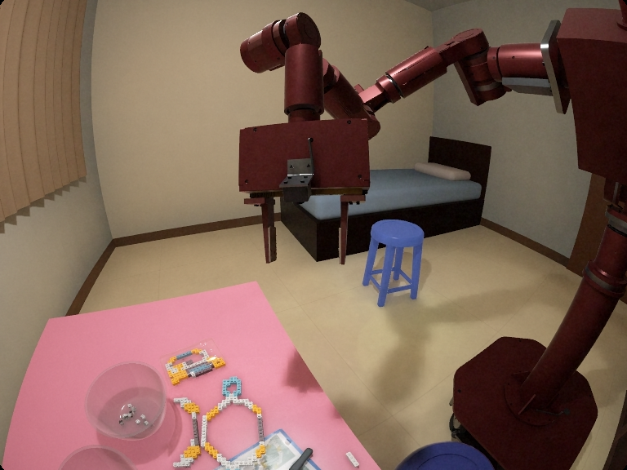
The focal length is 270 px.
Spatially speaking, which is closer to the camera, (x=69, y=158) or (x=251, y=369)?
(x=251, y=369)

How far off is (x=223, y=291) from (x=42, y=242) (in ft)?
4.440

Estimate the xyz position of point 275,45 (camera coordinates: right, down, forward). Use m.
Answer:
(-0.048, -0.240, 0.278)

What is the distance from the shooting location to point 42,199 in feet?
3.207

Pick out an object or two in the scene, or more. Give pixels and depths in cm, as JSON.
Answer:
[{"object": "clear bowl", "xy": [122, 387], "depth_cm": 30.3}, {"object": "blue stool", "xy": [412, 237], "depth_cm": 131.4}, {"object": "toy brick strip", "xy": [194, 447], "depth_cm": 25.3}]

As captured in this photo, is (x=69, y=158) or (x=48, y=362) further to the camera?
(x=69, y=158)

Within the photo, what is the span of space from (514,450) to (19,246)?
2095 millimetres

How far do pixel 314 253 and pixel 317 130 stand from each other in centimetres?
170.5

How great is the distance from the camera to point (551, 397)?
0.471 m

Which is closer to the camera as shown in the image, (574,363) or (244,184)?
(244,184)

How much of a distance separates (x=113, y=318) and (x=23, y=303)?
949 mm

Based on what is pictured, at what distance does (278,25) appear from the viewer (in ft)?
0.870

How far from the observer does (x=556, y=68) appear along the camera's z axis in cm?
26.2

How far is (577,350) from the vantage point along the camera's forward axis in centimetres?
40.6

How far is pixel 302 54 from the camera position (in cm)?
26.1

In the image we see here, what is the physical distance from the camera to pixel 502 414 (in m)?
0.543

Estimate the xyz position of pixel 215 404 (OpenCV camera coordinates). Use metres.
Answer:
(-0.148, 0.257, 0.332)

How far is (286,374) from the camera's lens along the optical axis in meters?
0.398
